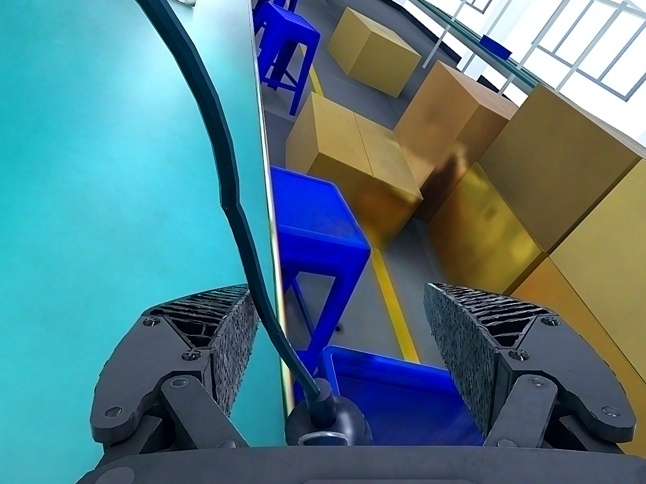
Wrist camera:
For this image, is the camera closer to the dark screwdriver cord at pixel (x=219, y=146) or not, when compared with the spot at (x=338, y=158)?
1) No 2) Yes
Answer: 2)
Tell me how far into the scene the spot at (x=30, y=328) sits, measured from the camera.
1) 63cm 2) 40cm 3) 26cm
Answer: 3)
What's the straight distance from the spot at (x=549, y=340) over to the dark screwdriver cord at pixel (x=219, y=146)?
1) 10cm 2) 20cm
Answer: 1)
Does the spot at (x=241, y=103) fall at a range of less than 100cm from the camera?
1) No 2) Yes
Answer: 2)
